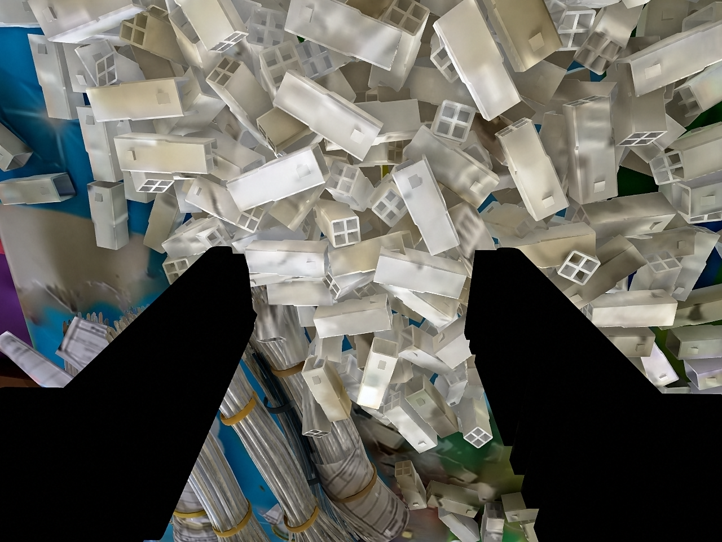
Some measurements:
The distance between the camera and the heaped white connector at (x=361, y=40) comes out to 0.095 m.
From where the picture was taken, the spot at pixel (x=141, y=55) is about 0.121 m away.
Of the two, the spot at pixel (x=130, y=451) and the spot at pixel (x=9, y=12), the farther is the spot at pixel (x=9, y=12).
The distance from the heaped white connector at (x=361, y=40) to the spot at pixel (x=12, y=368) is 0.736 m.
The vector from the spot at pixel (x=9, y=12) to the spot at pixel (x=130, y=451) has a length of 0.168 m.
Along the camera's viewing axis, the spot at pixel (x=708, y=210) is 0.118 m out.
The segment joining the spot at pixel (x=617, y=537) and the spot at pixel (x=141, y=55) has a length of 0.150 m.
